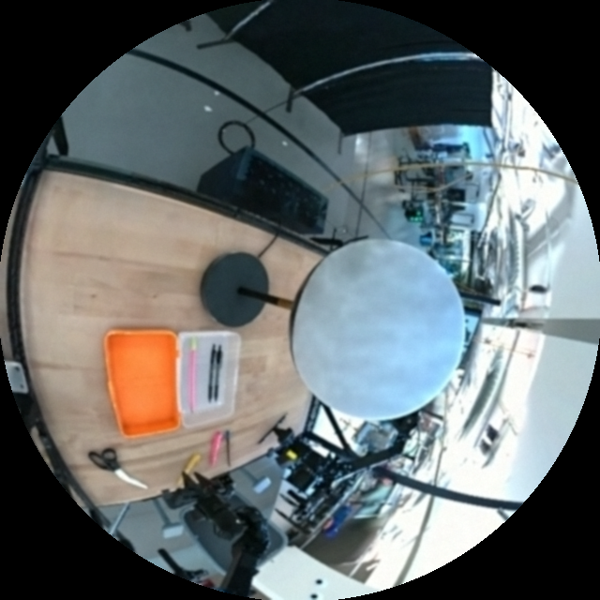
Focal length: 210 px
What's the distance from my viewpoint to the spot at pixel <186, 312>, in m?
0.344
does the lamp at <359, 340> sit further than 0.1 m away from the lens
Yes
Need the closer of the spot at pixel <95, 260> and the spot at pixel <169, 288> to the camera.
spot at pixel <95, 260>
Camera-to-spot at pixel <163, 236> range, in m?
0.284
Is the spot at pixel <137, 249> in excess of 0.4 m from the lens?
No
